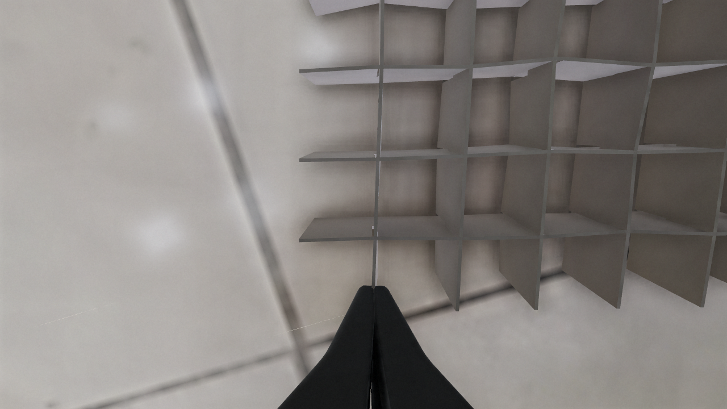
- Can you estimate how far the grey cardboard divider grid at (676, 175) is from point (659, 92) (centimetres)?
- about 2.4 centimetres
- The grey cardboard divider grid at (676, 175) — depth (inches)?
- about 4.3 inches
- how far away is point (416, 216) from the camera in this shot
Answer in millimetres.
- about 127 millimetres
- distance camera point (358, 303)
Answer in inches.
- about 3.6 inches
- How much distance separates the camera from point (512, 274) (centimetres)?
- about 11.8 centimetres
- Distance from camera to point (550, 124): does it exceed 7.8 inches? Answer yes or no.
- no
